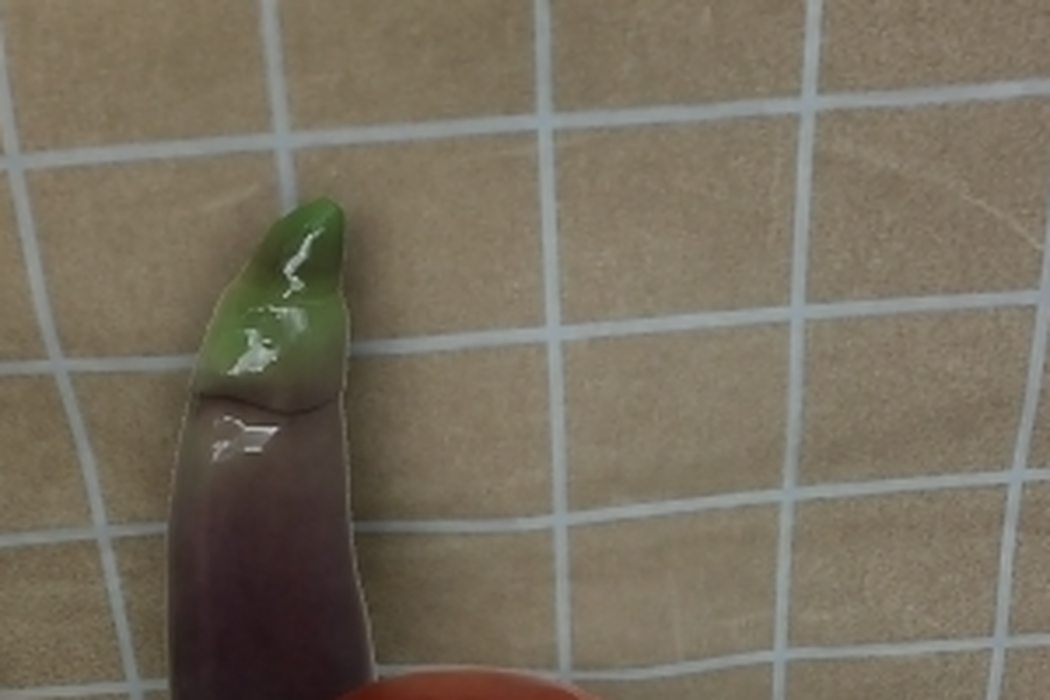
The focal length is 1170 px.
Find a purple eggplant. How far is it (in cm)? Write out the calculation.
Location: (246, 680)
Endpoints: (168, 524), (349, 511)
Size in pixels = sqrt((349 - 168)^2 + (524 - 511)^2) = 181 px
True size: about 3.3 cm
Distance = focal length * true size / size in pixels = 1170 * 3.3 / 181 = 21.3 cm
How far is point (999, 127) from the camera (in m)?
0.214
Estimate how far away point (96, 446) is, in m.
0.237
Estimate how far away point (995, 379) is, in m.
0.232
